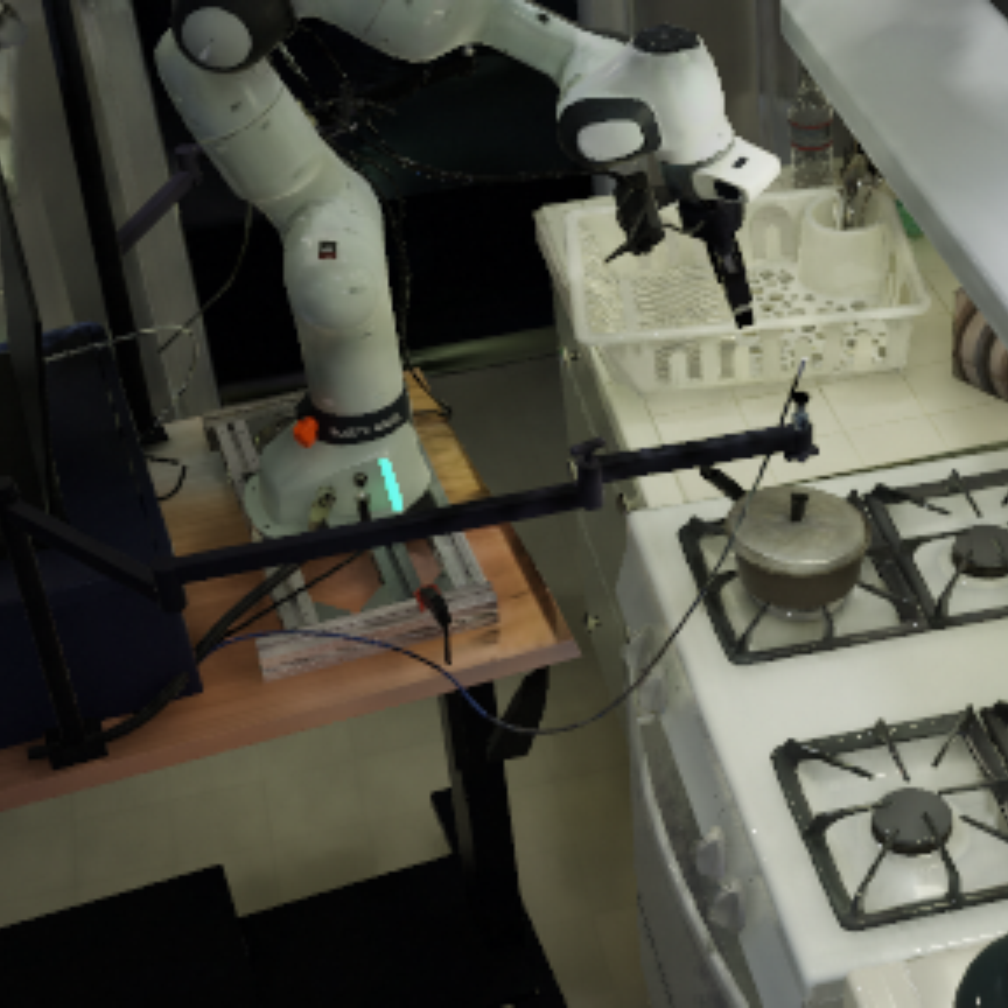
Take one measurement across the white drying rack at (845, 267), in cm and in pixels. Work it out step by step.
Actual span ~ 45.1 cm
Opposite edges: (570, 307), (919, 273)
Apparent span = sqrt((919 - 570)**2 + (307 - 273)**2) = 351 px
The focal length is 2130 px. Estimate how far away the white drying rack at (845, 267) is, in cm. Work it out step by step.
Distance = focal length * actual span / apparent span = 2130 * 45.1 / 351 = 273.7 cm
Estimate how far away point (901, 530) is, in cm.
256.6
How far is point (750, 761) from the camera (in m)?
2.202
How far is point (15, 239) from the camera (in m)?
2.235
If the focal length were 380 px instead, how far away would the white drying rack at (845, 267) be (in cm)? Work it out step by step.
Distance = focal length * actual span / apparent span = 380 * 45.1 / 351 = 48.8 cm
